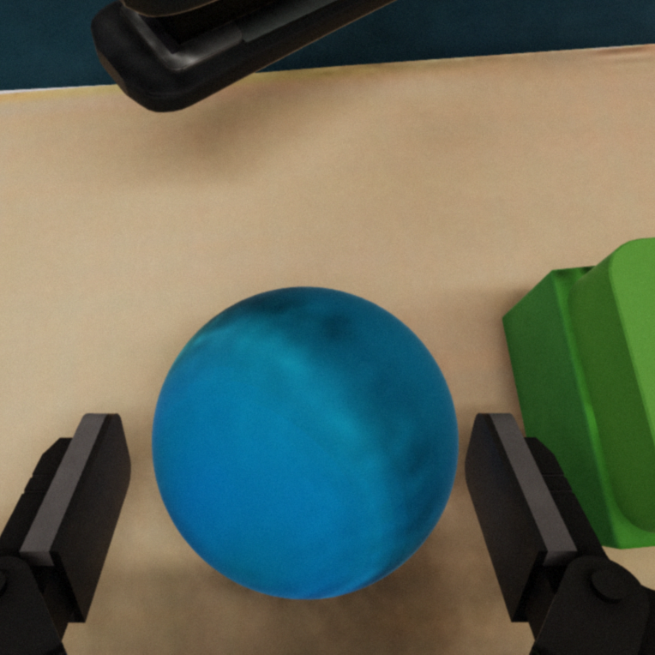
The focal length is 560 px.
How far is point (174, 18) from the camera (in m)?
0.116
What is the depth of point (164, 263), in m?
0.177
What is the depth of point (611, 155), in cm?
18.5
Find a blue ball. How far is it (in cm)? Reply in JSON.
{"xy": [295, 416], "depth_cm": 9.6}
